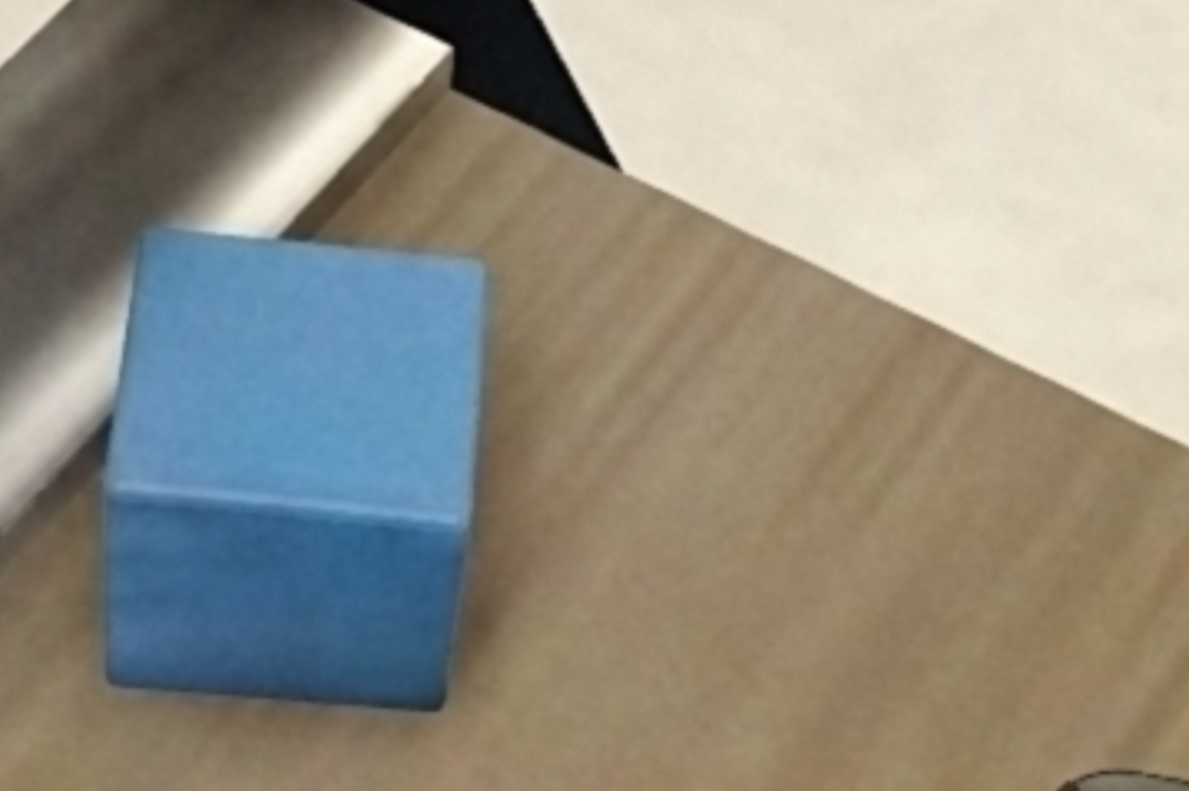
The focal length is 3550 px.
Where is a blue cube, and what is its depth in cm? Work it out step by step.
Location: (246, 375)
Edges: (271, 698), (308, 241)
Apparent span = sqrt((308 - 271)^2 + (698 - 241)^2) = 458 px
Real span: about 4.0 cm
Depth = focal length * real span / apparent span = 3550 * 4.0 / 458 = 31.0 cm
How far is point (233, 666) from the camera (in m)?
0.310
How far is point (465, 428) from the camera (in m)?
0.298
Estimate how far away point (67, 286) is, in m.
0.329
